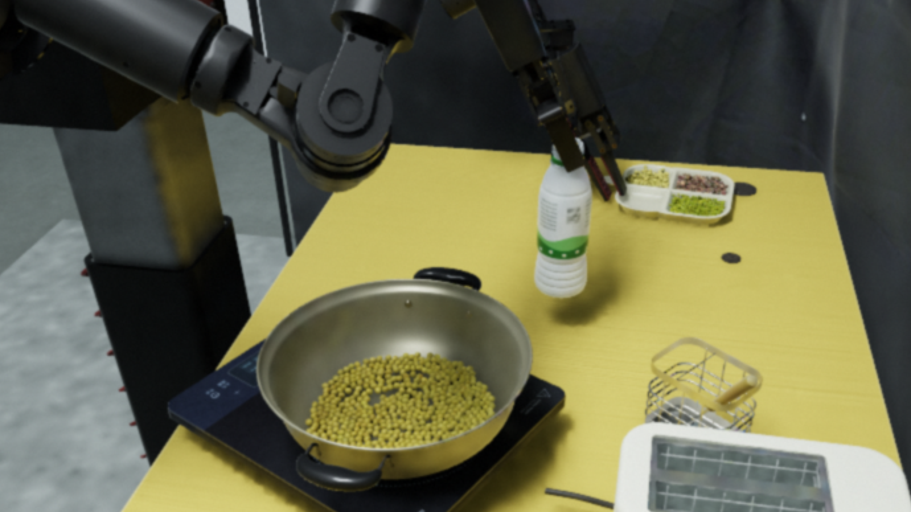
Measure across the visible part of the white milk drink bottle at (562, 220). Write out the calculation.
Physical size ~ 5.9 cm
Opposite edges: (538, 220), (589, 222)
Size in the image = sqrt((589 - 538)**2 + (222 - 220)**2) = 51 px
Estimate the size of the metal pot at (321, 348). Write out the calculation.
Physical size ~ 26.2 cm
Opposite edges: (271, 408), (531, 346)
Size in the image = sqrt((531 - 271)**2 + (408 - 346)**2) = 267 px
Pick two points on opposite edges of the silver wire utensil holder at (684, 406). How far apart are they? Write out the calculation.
Physical size ~ 11.2 cm
Opposite edges: (653, 378), (758, 389)
Size in the image = sqrt((758 - 653)**2 + (389 - 378)**2) = 106 px
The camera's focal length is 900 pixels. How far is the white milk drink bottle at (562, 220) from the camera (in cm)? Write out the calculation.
Depth = focal length * physical size / size in the image = 900 * 5.9 / 51 = 104.1 cm
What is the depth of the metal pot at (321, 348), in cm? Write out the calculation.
Depth = focal length * physical size / size in the image = 900 * 26.2 / 267 = 88.3 cm
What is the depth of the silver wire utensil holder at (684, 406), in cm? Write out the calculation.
Depth = focal length * physical size / size in the image = 900 * 11.2 / 106 = 95.1 cm
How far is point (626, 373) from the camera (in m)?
1.05
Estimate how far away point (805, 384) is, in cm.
103.5
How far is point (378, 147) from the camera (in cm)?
64.4
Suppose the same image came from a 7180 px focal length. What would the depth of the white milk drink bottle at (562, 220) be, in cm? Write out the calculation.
Depth = focal length * physical size / size in the image = 7180 * 5.9 / 51 = 830.6 cm
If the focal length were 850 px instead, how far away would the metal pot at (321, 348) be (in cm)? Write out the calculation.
Depth = focal length * physical size / size in the image = 850 * 26.2 / 267 = 83.4 cm
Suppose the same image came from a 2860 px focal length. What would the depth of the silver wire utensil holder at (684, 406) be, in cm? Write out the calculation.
Depth = focal length * physical size / size in the image = 2860 * 11.2 / 106 = 302.2 cm
